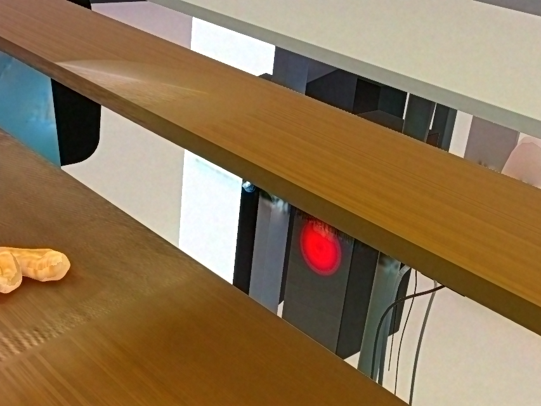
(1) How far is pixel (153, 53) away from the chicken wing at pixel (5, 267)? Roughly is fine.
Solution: 23 cm
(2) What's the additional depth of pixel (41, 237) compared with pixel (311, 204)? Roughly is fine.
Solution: 18 cm
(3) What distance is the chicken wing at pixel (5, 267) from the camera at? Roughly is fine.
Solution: 52 cm
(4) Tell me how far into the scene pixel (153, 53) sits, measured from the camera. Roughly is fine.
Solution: 65 cm
